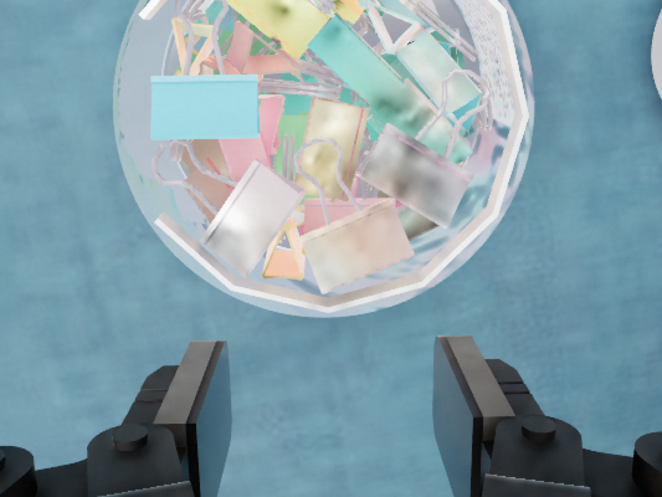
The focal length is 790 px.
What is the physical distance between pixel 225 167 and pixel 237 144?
1.40 inches

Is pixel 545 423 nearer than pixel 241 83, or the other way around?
pixel 545 423

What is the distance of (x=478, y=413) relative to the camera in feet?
0.401

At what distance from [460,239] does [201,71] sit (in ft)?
0.249

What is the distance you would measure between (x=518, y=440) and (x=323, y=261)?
0.094m

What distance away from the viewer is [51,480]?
0.113 m

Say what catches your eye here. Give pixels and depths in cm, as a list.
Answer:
- binder clip (234, 95): 18.9 cm

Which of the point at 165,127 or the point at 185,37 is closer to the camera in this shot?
the point at 165,127

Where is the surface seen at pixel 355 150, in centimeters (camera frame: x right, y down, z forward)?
(0.7, -2.6, 20.9)

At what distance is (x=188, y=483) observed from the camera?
93 millimetres

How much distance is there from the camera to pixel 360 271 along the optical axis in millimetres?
196

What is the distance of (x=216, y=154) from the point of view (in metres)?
0.233

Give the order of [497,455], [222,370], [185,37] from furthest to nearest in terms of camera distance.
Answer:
[185,37] → [222,370] → [497,455]

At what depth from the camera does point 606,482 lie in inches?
4.34

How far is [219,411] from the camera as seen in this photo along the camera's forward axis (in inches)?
5.67

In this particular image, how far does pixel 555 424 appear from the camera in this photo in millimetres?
113

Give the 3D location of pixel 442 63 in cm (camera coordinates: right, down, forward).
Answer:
(2.9, -4.8, 20.5)
